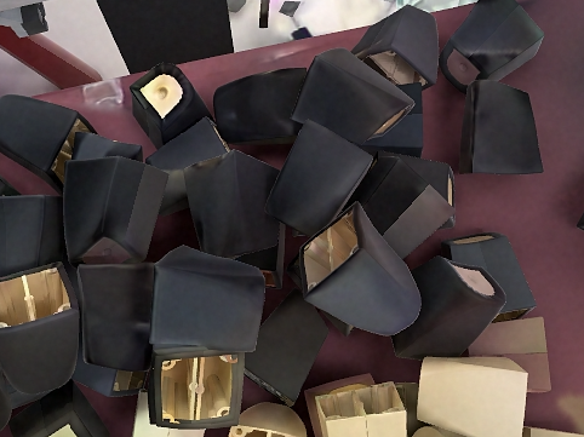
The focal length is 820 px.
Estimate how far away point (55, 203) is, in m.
0.593
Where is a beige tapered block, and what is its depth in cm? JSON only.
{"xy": [456, 391], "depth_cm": 55.5}
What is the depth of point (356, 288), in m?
0.539
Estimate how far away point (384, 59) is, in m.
0.675
